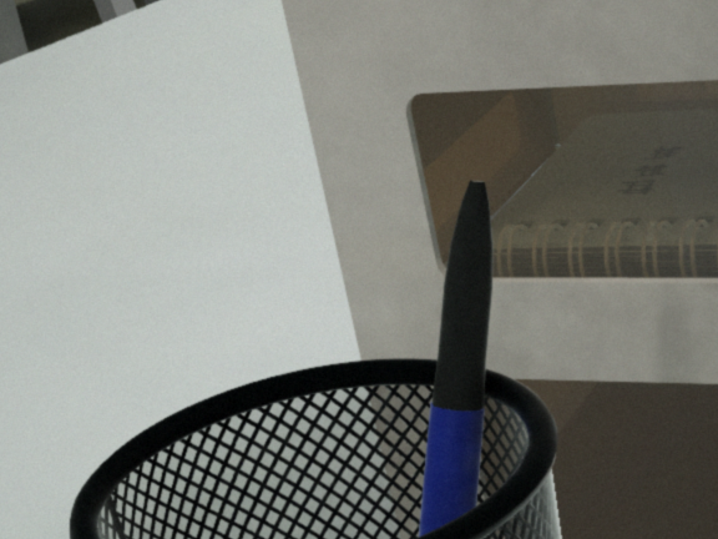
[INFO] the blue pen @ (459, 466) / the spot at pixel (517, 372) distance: 7.8 cm
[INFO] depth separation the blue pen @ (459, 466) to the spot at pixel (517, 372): 7.5 cm
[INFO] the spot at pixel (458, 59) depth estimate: 45.8 cm
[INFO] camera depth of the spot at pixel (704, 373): 46.3 cm
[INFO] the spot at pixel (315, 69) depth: 47.5 cm
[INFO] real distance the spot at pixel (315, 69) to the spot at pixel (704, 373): 10.7 cm
